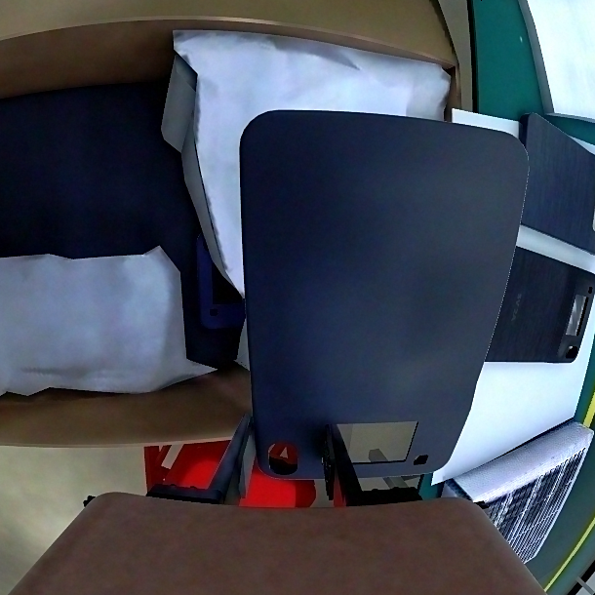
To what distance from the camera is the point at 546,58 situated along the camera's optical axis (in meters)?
0.28

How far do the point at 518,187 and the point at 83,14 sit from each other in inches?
13.46

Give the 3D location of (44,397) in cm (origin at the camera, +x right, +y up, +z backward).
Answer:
(-30.7, -12.2, -36.1)

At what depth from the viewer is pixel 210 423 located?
344mm

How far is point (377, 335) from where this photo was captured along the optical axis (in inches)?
6.46

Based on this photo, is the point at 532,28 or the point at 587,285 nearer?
the point at 532,28

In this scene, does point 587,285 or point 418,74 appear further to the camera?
point 587,285

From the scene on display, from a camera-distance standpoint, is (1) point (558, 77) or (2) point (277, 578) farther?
(1) point (558, 77)

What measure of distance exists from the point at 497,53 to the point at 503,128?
0.09 m

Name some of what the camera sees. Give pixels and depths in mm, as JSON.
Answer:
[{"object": "white foam board", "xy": [583, 17], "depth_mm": 273}, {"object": "dark phone case", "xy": [342, 268], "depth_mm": 150}, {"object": "navy blue phone case", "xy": [550, 184], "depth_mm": 311}]

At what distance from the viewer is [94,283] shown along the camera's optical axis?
0.36 m

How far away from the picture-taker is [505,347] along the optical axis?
34.0 cm

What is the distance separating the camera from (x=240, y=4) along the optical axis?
241 millimetres

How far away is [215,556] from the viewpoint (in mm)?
78

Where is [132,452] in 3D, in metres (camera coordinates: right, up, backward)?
(-0.534, -0.500, -1.031)

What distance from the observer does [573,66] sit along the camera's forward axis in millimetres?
285

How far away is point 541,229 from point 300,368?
0.31 meters

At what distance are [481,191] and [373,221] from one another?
4.8 centimetres
